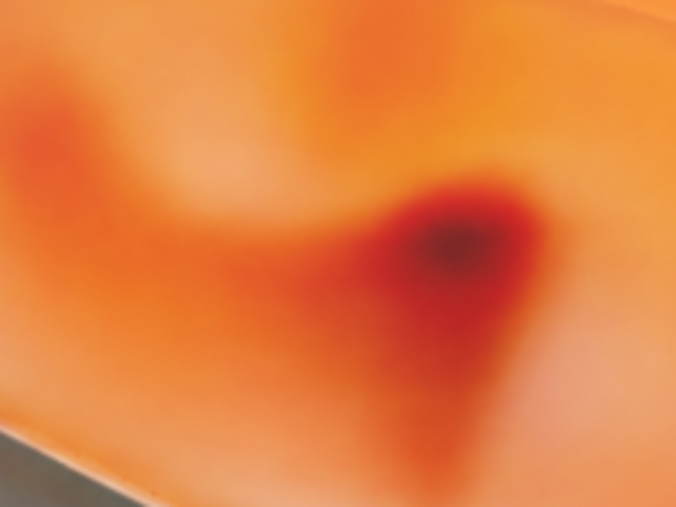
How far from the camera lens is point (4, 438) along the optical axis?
0.108m

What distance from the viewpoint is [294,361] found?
85 millimetres

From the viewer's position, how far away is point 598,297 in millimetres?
86

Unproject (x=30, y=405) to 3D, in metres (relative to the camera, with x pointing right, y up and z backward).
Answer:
(-0.013, -0.006, -0.084)

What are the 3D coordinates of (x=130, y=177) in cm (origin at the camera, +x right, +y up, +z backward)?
(-0.8, 0.3, -8.0)

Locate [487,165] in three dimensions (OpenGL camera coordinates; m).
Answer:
(0.006, 0.003, -0.082)

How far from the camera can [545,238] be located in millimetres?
84

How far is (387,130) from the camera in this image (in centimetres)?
8.1

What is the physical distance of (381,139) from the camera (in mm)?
81

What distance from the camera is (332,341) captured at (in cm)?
8.5

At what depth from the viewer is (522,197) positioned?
0.083m

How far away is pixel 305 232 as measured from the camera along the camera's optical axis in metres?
0.083
